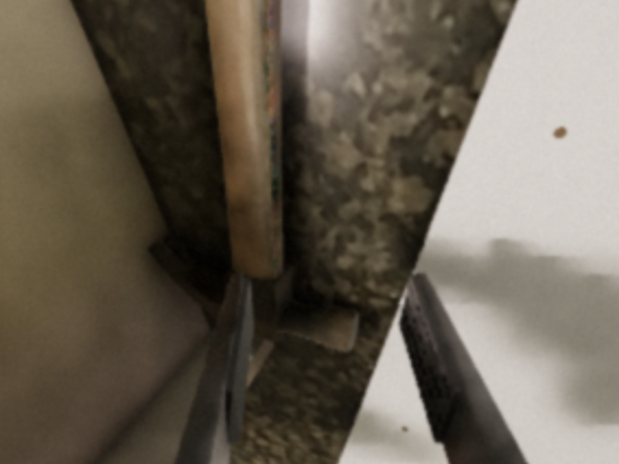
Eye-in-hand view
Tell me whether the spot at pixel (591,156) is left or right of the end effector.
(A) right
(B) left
A
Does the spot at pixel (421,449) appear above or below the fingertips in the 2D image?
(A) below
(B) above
A
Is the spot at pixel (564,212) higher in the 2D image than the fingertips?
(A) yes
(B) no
A
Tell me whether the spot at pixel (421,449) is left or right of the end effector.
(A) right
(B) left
A
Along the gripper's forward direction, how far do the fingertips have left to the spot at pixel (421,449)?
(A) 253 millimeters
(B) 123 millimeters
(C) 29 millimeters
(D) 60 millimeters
C
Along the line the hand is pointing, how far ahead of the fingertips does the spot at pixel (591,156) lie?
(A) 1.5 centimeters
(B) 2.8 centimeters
B
